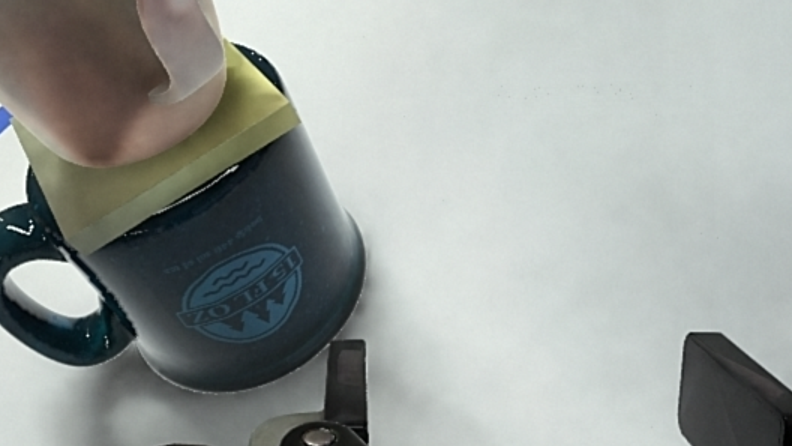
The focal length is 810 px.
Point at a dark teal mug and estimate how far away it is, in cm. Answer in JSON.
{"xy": [251, 250], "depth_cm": 26.3}
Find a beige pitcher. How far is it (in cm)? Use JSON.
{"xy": [45, 24], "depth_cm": 20.4}
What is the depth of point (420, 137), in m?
0.368
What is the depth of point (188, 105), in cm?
23.6
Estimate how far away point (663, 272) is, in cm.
28.7
